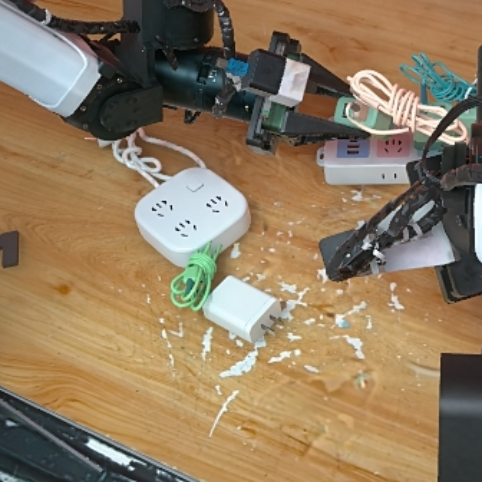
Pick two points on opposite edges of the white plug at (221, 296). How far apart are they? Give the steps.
Physical span ≈ 10.3 cm
Edge pixels: (186, 262), (262, 336)
Apparent span = √((262 - 186)² + (336 - 262)²) = 106 px
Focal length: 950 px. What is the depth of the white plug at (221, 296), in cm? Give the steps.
Distance = focal length · physical span / apparent span = 950 · 10.3 / 106 = 92.3 cm
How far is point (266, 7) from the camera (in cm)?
121.8
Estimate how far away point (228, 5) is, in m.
1.228
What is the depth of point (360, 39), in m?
1.161
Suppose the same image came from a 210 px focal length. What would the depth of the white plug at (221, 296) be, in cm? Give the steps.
Distance = focal length · physical span / apparent span = 210 · 10.3 / 106 = 20.4 cm
